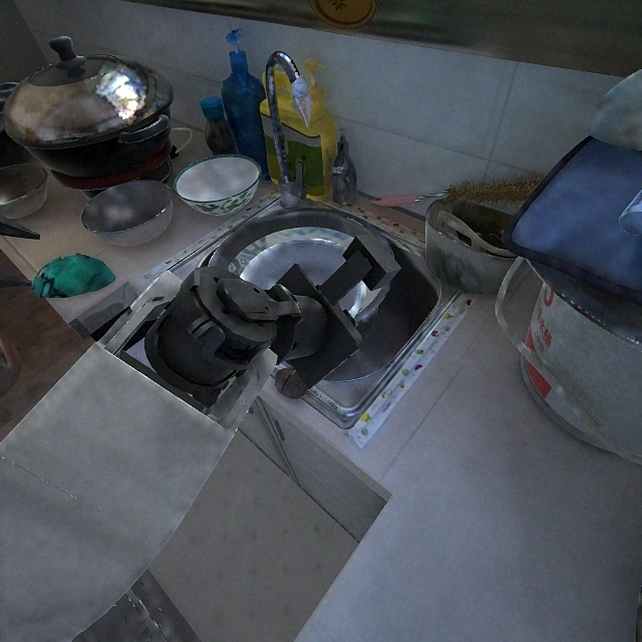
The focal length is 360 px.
### Out of the silver bowl at 130,224 and the pink handled long brush at 489,195, which is closer in?
The pink handled long brush.

### Estimate the distance between the camera and the large steel domed lid at 97,93. Report lengths in centimetres.
About 67.8 centimeters.

### Grasp planning: width of the silver bowl at 130,224 (centimetres)?
About 17.9 centimeters.

### Do you know how wide the large steel domed lid at 97,93 is (centimetres)?
About 25.4 centimeters.

